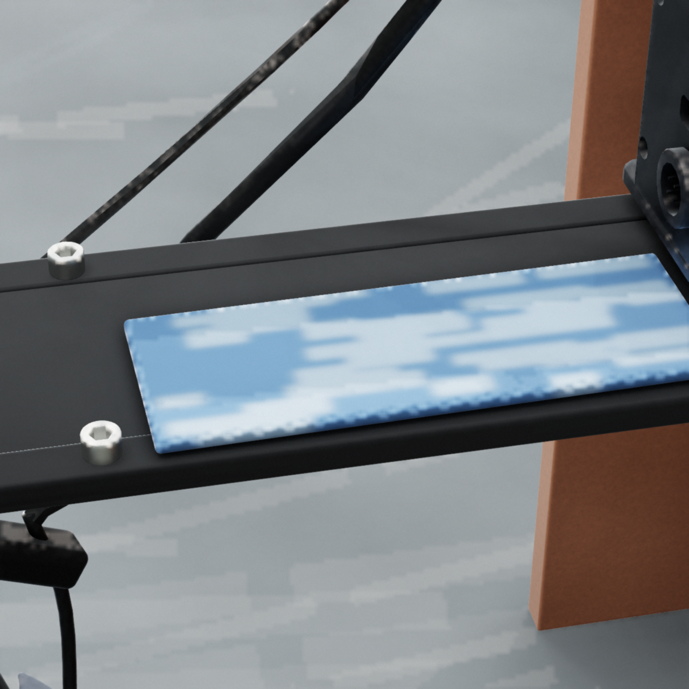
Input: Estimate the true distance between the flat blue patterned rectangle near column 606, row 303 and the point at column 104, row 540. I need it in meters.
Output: About 1.07 m apart.
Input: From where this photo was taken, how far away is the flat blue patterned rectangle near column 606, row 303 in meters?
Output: I'd estimate 0.46 m.
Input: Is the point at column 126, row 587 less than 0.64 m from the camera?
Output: no
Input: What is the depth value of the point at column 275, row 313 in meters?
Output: That's 0.45 m.
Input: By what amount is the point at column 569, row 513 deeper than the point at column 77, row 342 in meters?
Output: Approximately 0.91 m.
